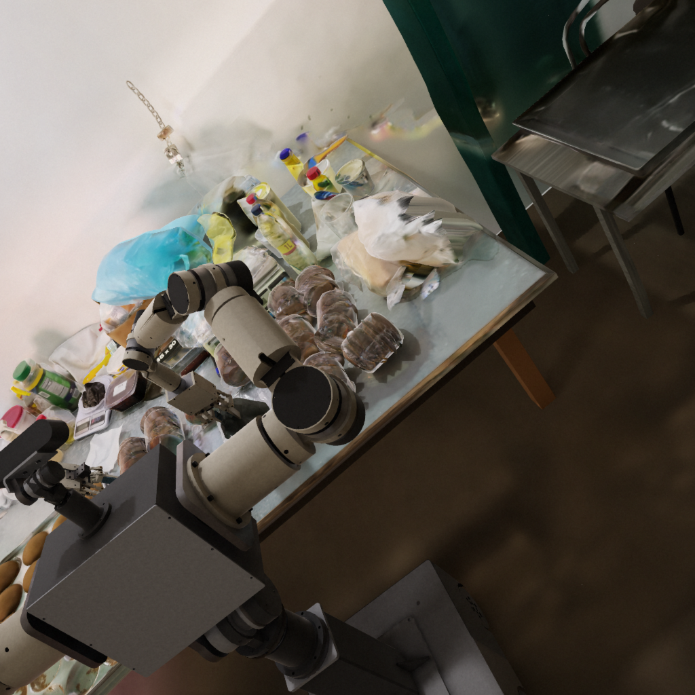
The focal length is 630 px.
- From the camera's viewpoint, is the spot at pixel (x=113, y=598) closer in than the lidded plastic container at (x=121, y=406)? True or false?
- true
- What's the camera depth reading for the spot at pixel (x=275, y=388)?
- approximately 1.03 meters
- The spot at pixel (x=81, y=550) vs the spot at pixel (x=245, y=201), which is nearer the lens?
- the spot at pixel (x=81, y=550)
